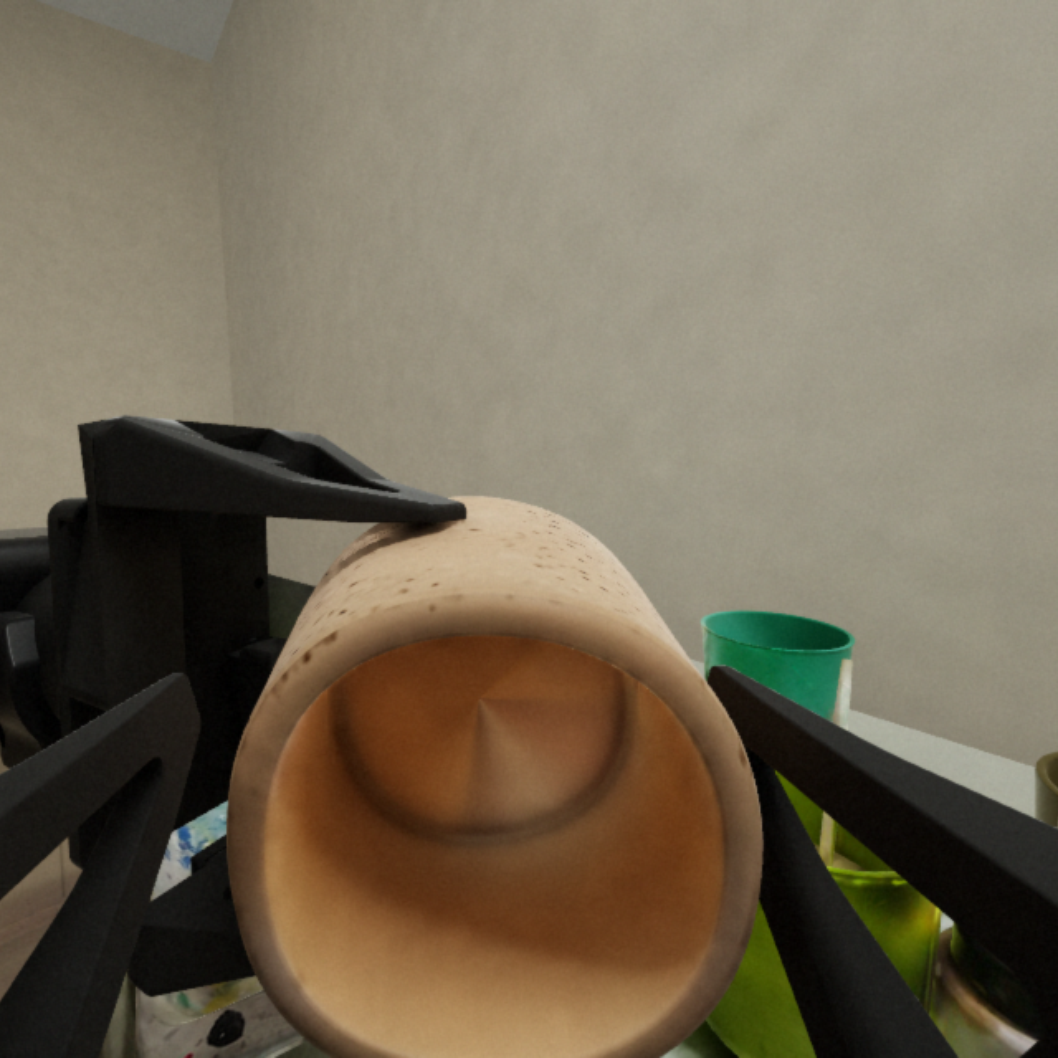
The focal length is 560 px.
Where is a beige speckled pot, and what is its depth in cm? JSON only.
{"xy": [390, 756], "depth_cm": 14.2}
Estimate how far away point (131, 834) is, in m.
0.091
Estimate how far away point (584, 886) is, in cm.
11.3
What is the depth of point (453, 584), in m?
0.079
